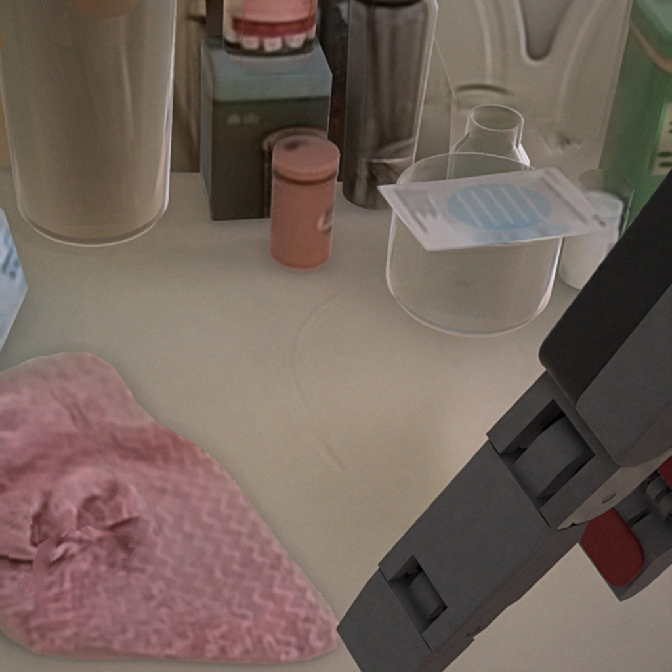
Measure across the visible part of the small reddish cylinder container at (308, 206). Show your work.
Actual size ≈ 4.2 cm
Edge pixels: (270, 220), (332, 225)
Apparent size = √((332 − 270)² + (225 − 220)²) = 62 px
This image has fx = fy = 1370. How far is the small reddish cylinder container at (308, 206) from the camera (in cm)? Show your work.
Distance from the camera = focal length × actual size ÷ apparent size = 1370 × 4.2 ÷ 62 = 92.8 cm
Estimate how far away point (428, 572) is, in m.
0.452
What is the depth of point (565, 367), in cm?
38.5
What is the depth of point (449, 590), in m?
0.446
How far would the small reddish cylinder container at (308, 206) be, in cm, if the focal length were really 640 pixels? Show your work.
Distance from the camera = focal length × actual size ÷ apparent size = 640 × 4.2 ÷ 62 = 43.4 cm
